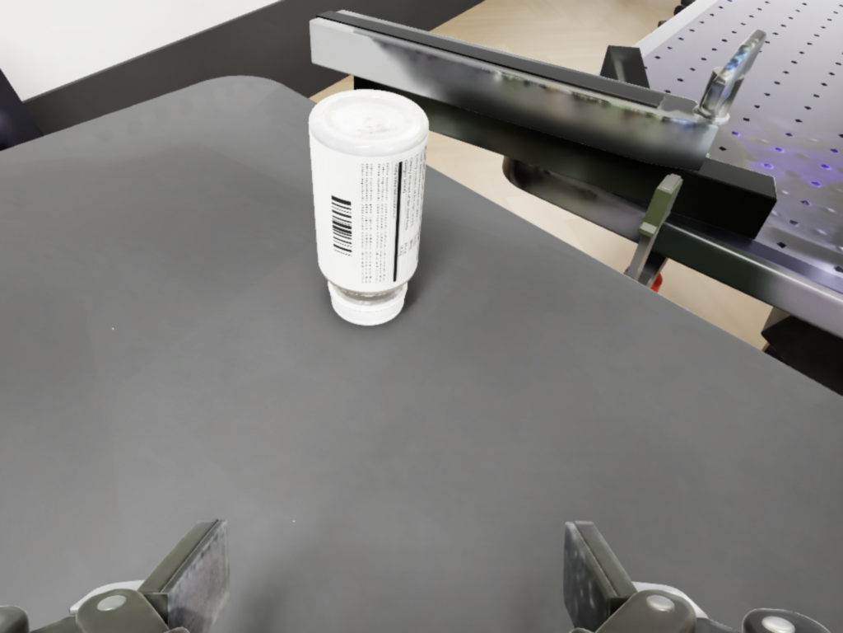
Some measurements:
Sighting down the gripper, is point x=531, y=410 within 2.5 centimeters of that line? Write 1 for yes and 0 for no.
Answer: 0
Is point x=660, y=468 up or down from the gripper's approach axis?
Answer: down
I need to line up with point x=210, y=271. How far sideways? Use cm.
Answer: left by 10.9
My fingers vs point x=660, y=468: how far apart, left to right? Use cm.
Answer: right by 11.1
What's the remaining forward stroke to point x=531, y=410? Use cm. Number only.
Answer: 11.9
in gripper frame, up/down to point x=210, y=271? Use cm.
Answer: up by 6.7
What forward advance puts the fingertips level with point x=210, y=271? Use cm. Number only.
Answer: 17.6
